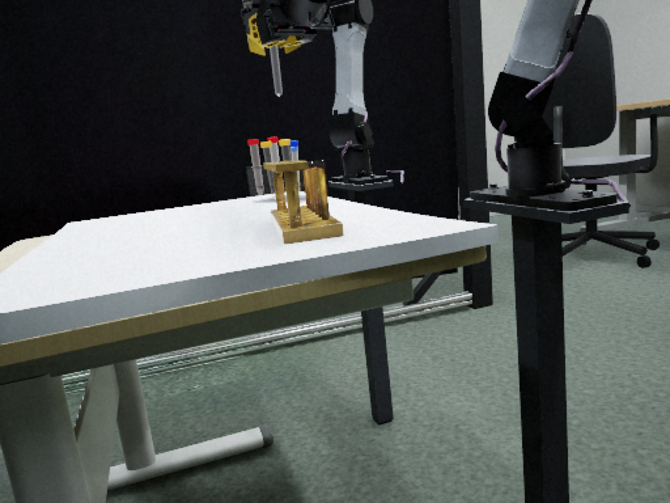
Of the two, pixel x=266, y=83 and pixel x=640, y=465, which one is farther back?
pixel x=266, y=83
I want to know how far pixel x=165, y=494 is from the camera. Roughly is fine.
1.2 metres
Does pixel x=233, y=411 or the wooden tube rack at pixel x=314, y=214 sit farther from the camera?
pixel x=233, y=411
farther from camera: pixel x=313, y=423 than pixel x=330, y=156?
no
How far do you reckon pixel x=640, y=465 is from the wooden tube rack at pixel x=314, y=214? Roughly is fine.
0.9 metres
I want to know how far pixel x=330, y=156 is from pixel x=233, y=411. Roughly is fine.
1.0 metres
